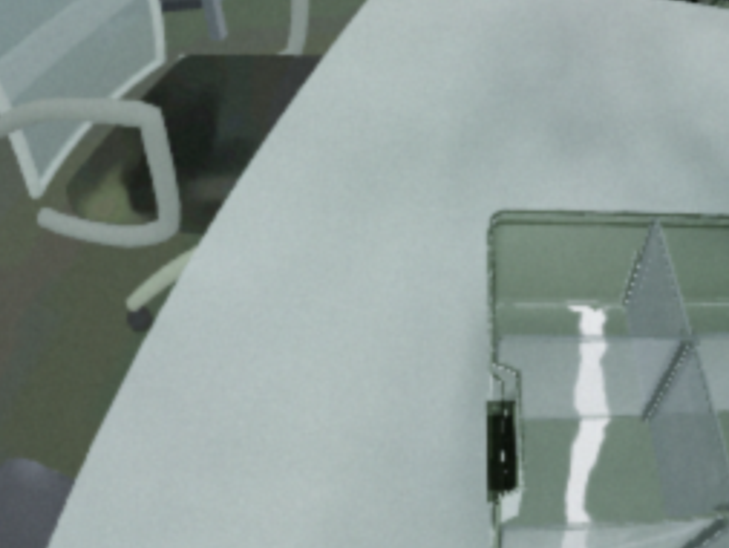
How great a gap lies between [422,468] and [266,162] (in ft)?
0.594

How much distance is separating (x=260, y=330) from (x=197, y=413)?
42 millimetres

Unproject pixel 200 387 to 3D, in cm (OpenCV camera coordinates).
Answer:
(-6.2, 4.2, 21.2)

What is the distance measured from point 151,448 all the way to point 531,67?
298mm

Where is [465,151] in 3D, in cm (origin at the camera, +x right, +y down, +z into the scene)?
(5.0, -6.2, 28.7)

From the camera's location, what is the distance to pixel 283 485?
7.21 inches

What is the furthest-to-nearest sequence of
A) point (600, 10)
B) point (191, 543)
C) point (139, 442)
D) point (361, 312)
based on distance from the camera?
point (600, 10)
point (361, 312)
point (139, 442)
point (191, 543)

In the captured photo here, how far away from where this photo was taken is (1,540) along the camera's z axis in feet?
2.051

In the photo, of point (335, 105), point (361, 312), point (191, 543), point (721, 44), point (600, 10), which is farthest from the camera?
point (600, 10)

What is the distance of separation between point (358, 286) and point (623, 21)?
30.9 cm

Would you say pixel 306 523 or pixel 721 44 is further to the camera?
pixel 721 44

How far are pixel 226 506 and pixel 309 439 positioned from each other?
37 mm

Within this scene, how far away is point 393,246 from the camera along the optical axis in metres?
0.248

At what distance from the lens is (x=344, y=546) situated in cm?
16.7

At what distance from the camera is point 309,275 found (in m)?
0.243

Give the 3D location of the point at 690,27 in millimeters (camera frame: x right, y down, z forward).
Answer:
(243, -190, 371)

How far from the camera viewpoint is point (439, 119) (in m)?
0.308

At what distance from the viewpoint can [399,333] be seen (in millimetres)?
218

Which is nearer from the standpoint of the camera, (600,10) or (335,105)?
(335,105)

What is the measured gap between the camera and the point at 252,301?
0.237 m

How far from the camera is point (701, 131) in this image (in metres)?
0.282

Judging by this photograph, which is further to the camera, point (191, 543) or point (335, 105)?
point (335, 105)

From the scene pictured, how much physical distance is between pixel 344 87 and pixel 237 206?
112 mm
